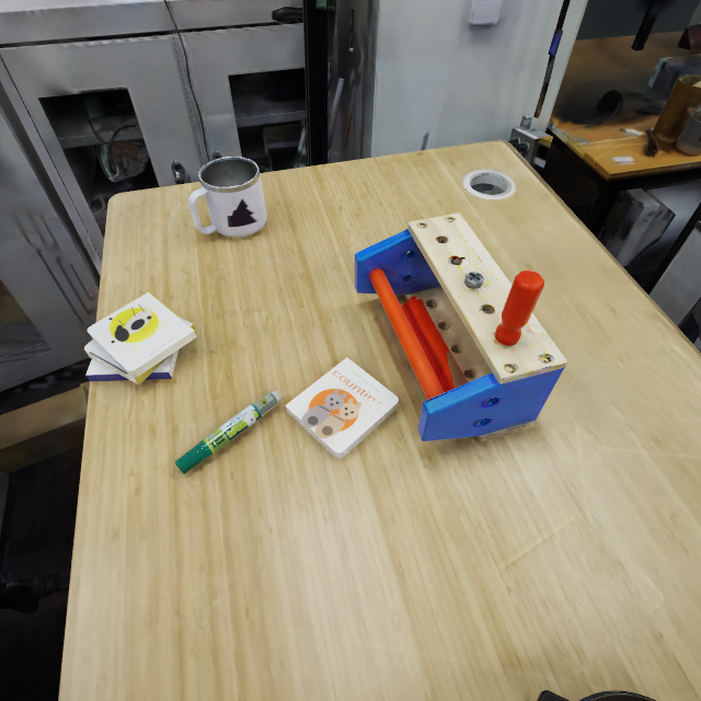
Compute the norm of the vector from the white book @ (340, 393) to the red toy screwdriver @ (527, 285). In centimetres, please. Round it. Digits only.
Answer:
25
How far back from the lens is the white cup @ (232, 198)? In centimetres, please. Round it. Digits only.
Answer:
70
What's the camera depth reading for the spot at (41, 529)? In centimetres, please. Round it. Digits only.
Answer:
136
